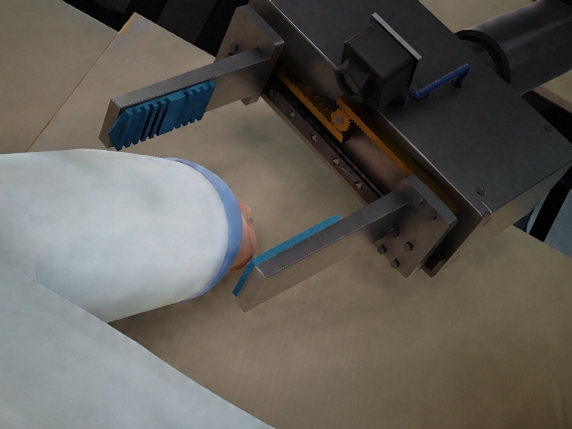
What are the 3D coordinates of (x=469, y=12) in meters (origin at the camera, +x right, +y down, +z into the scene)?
(0.164, -0.181, 0.798)

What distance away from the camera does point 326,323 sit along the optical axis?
0.39 meters

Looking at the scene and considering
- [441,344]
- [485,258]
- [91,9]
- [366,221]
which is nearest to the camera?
[366,221]

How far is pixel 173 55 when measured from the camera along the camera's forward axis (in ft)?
1.58

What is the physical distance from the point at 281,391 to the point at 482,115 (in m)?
0.15

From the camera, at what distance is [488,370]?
42.4cm

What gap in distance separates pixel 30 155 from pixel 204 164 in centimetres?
16.8

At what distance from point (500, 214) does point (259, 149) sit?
138 mm

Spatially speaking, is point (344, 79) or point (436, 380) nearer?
point (344, 79)

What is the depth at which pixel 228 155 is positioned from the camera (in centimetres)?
44.1

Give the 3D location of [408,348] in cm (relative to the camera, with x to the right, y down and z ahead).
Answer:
(5.6, 6.1, 40.6)

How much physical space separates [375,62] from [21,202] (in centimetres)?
15.9

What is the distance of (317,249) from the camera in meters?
0.32

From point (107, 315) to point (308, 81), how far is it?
16.0 cm

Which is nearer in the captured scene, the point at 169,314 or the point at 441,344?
the point at 169,314

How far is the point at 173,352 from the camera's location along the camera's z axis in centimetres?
33.5

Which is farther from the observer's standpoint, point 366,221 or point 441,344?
point 441,344

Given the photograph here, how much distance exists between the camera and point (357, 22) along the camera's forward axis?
1.325 ft

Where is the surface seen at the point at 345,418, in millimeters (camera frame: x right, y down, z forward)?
(24, 82, 355)

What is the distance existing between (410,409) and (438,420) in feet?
0.05

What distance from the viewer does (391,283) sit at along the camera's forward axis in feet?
1.43

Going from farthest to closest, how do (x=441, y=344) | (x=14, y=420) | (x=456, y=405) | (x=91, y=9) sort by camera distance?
(x=91, y=9) > (x=441, y=344) > (x=456, y=405) > (x=14, y=420)

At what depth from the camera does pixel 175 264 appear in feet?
0.95
